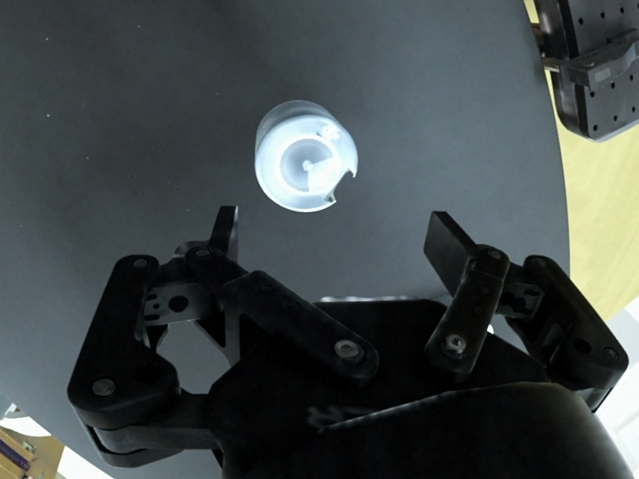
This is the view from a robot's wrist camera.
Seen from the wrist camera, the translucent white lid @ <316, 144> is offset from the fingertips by 0.3 centimeters left.
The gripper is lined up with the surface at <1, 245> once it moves 27.2 centimeters left and 7.4 centimeters down.
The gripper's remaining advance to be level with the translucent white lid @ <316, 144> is 4.7 centimeters.
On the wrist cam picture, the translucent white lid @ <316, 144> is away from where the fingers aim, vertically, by 2.1 centimeters up.
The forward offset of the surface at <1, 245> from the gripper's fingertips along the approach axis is 9.1 centimeters.
